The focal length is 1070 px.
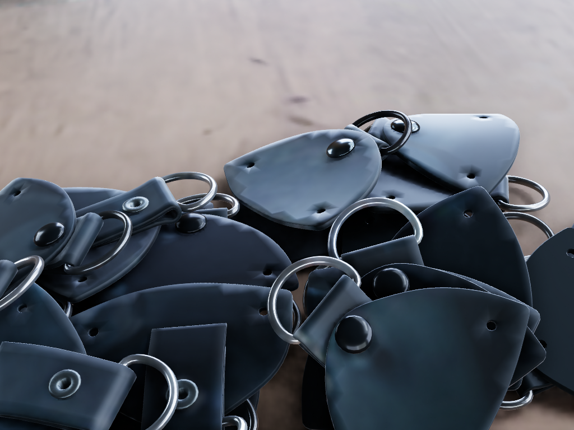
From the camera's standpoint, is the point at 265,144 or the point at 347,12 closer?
the point at 265,144

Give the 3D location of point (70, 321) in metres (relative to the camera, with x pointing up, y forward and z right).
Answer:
(-0.023, 0.234, -0.047)

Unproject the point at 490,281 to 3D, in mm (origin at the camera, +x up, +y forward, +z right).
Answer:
(-15, 244, 47)

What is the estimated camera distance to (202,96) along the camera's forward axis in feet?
1.096

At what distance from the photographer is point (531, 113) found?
1.054ft

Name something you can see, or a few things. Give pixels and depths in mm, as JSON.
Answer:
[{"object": "riveted leather fob", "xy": [397, 372], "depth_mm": 222}]

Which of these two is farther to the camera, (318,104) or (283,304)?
(318,104)

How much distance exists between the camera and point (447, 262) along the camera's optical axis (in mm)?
249

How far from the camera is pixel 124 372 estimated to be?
222 mm

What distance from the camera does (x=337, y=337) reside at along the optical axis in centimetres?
22.1

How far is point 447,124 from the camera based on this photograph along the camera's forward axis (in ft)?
0.997

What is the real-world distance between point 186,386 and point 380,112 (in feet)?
0.352

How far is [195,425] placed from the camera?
21.6 cm

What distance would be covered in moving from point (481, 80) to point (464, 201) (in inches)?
3.52

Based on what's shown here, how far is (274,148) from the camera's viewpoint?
29.8cm

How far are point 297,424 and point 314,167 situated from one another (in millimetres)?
77

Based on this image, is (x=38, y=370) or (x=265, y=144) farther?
(x=265, y=144)

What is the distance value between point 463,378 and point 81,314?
0.085 metres
